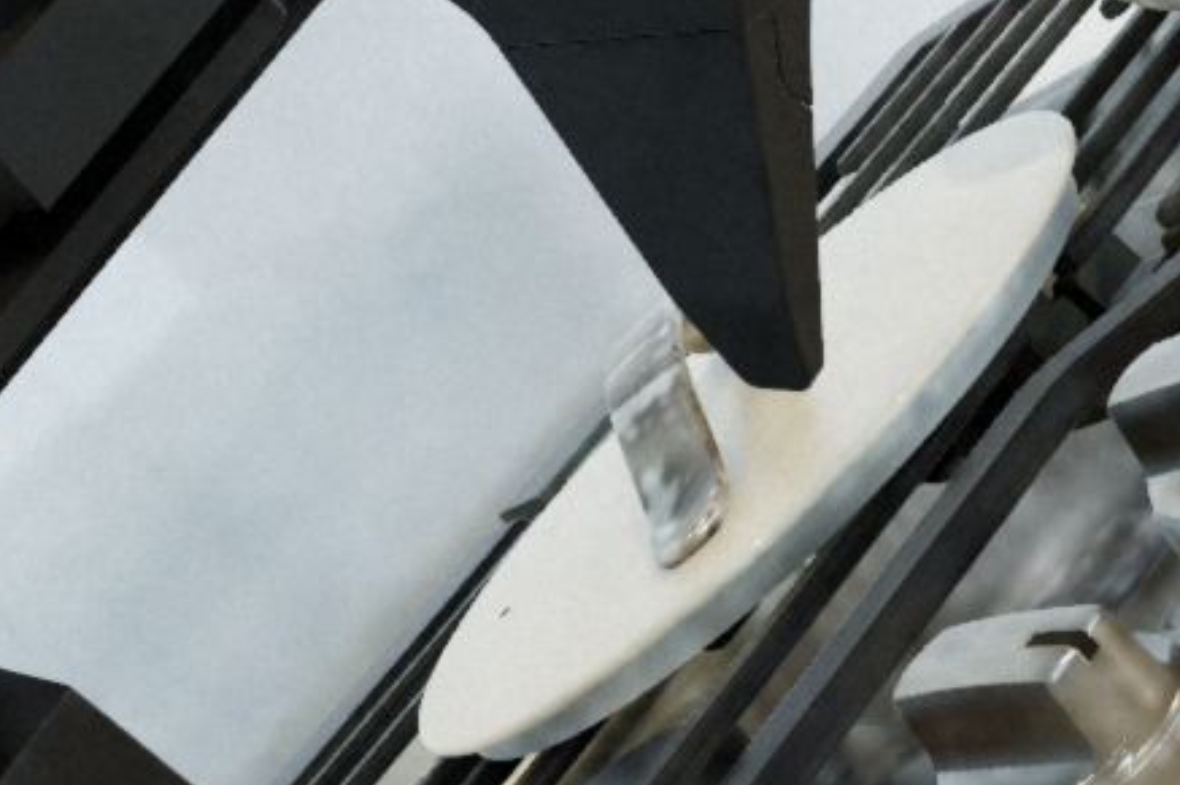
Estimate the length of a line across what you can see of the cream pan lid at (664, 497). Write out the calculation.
True size ≈ 20.0 cm
Edges: (421, 741), (1052, 110)
Apparent size = √((1052 − 421)² + (741 − 110)²) = 892 px
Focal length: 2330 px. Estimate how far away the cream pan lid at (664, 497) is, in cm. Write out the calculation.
Distance from the camera = focal length × true size / apparent size = 2330 × 20.0 / 892 = 52.2 cm
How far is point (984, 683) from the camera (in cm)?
31.6
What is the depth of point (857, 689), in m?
0.39
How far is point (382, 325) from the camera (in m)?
0.78
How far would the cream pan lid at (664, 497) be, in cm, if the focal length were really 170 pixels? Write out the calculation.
Distance from the camera = focal length × true size / apparent size = 170 × 20.0 / 892 = 3.8 cm
